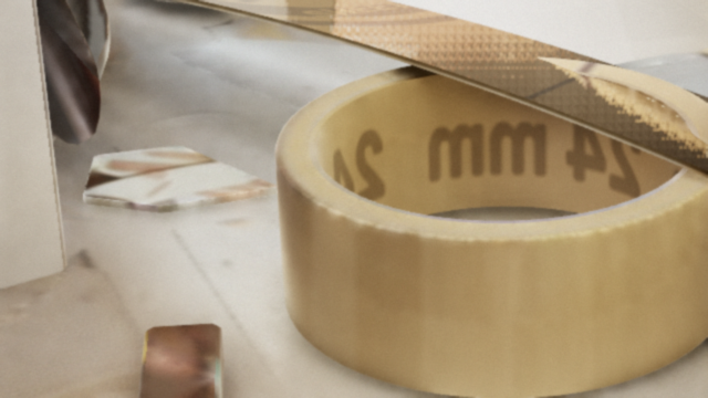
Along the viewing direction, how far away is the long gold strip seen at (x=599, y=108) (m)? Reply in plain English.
0.449 m or so.
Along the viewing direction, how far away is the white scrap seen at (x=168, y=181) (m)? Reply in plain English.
0.514 m or so.
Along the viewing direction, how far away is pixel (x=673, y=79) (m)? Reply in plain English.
0.571 m or so.
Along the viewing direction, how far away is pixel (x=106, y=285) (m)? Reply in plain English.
0.468 m or so.
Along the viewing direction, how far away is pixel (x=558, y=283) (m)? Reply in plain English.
0.401 m or so.
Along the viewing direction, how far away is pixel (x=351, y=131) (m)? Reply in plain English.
0.468 m or so.
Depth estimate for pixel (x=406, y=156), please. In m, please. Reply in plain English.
Looks like 0.485 m.
